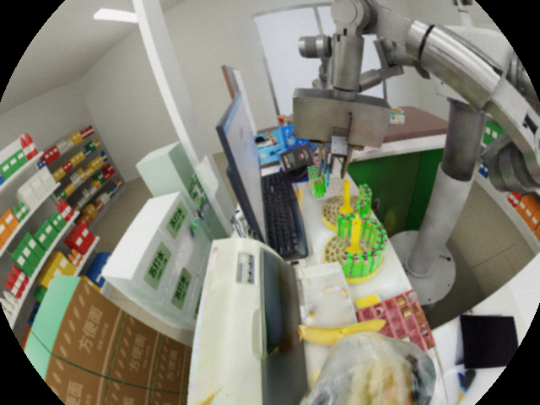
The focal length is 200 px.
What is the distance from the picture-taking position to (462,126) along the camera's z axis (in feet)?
1.22

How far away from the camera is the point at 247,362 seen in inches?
7.81

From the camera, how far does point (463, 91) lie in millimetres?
119

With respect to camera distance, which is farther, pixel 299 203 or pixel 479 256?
pixel 479 256

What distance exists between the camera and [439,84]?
0.37 meters

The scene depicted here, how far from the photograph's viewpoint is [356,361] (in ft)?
0.66

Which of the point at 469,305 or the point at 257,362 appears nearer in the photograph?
the point at 257,362

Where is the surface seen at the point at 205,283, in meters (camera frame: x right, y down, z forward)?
(-0.107, 0.133, 0.298)

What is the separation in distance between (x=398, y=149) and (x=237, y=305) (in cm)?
98.5

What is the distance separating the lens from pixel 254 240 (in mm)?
375

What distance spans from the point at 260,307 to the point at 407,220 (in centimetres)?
131.2

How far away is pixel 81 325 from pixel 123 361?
0.22 metres

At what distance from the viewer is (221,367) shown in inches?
7.38

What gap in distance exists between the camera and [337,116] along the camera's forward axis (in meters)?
0.29

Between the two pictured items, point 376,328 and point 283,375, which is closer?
point 283,375

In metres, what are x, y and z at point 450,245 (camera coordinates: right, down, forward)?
(1.412, 0.341, 1.075)

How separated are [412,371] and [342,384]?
0.12 m
